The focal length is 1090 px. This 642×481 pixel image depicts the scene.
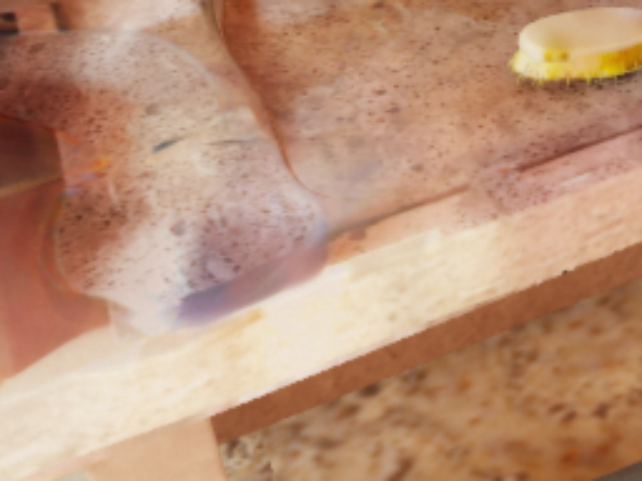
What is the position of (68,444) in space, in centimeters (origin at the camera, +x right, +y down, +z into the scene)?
(-15.6, 12.7, 70.7)

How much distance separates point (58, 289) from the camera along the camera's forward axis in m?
0.72

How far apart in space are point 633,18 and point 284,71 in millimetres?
280

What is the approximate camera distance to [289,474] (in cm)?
169.9

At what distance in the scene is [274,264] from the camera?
0.71m

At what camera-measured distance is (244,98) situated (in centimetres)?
82.9

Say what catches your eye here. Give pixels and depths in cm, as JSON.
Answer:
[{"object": "yellow scrubbing brush", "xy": [620, 28], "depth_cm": 80.7}]

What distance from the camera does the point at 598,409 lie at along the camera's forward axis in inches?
67.38

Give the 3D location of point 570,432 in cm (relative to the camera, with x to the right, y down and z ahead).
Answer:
(39.0, 29.7, 169.0)

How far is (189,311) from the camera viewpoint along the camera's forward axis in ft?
2.27

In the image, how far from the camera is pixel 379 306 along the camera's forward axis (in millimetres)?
732

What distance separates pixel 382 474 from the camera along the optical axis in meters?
1.68

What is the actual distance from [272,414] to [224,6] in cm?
89.7
